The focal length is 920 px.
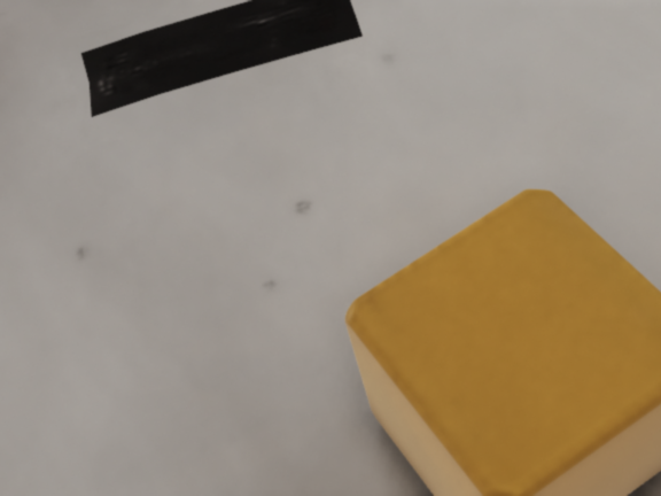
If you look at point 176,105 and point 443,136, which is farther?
point 176,105

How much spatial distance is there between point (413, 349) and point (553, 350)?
0.94 inches

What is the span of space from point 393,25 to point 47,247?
4.75 inches

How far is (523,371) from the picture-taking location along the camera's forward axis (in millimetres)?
158

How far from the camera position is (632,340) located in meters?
0.16

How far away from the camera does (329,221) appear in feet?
0.79

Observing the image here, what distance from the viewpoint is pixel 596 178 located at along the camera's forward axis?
0.775 feet

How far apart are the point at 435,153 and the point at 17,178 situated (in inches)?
4.80

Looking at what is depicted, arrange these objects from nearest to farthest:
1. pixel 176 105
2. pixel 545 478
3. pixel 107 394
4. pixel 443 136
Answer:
pixel 545 478 < pixel 107 394 < pixel 443 136 < pixel 176 105

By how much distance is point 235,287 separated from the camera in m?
0.23

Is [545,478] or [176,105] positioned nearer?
[545,478]

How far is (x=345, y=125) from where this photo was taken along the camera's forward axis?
0.851 feet

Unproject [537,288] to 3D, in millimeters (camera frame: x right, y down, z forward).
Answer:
(37, 7, 167)

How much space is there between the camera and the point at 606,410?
0.500ft

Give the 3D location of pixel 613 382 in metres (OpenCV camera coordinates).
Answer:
(0.047, 0.022, 0.155)

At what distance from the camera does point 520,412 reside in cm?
15.5

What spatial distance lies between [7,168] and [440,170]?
0.13 m

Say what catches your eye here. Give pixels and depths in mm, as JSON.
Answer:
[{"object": "yellow block", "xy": [475, 386], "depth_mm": 158}]
